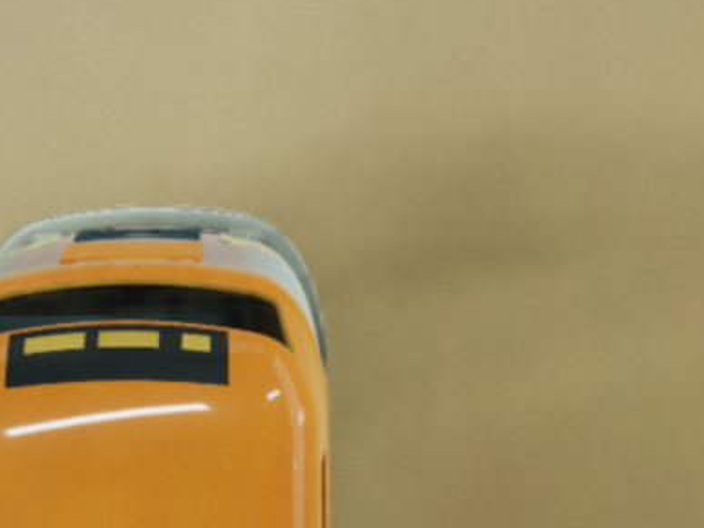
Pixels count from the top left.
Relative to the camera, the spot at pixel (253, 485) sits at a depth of 12.0 cm.
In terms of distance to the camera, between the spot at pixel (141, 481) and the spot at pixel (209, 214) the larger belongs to the spot at pixel (209, 214).
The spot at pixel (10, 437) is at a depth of 11.7 cm.
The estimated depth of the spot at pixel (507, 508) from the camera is 24.3 cm.
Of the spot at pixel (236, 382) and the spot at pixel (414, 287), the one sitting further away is the spot at pixel (414, 287).
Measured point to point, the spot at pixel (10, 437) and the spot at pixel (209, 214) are 5.3 cm apart.
